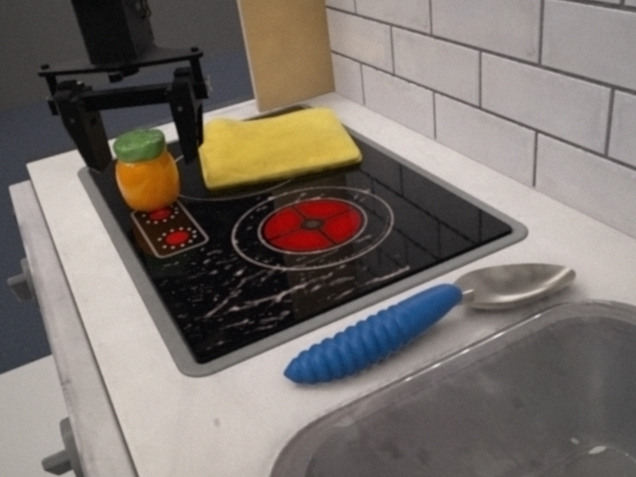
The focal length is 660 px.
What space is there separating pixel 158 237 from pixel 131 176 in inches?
1.81

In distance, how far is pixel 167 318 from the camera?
0.33 metres

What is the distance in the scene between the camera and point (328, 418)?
0.846 feet

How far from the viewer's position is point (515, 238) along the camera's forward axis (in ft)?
1.16

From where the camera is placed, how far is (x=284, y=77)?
1.891ft

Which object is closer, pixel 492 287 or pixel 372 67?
pixel 492 287

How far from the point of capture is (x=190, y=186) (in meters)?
0.46

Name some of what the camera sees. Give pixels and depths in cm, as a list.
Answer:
- spoon [368,334]: 27.6 cm
- yellow cloth [232,146]: 49.4 cm

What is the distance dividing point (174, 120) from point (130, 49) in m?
0.05

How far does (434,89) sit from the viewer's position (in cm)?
46.4

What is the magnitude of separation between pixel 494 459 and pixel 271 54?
1.293 ft

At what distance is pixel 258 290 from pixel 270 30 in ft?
0.96

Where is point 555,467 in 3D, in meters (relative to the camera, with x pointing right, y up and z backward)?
(0.106, -0.102, -0.292)

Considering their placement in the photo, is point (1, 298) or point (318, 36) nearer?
point (318, 36)

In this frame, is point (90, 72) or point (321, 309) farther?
point (90, 72)

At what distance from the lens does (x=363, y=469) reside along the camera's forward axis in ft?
0.85

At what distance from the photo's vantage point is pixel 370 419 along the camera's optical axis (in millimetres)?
259

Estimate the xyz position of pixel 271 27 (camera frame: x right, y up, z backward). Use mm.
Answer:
(-38, 176, -553)
